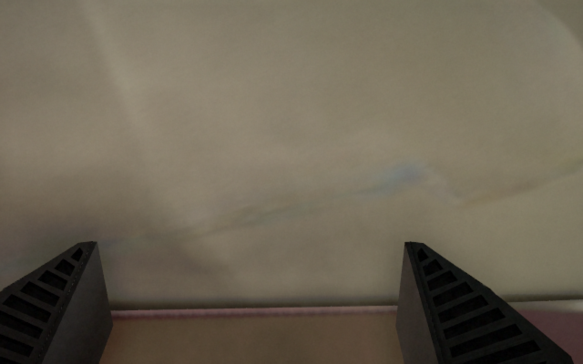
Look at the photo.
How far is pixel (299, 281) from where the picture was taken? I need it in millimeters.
approximately 184 mm
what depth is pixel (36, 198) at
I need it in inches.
approximately 7.3 in
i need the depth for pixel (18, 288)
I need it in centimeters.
approximately 13.7 cm
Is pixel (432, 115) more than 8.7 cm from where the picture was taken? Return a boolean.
true
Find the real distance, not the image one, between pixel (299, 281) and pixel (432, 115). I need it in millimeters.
approximately 62 mm
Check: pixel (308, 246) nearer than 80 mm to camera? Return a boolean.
false
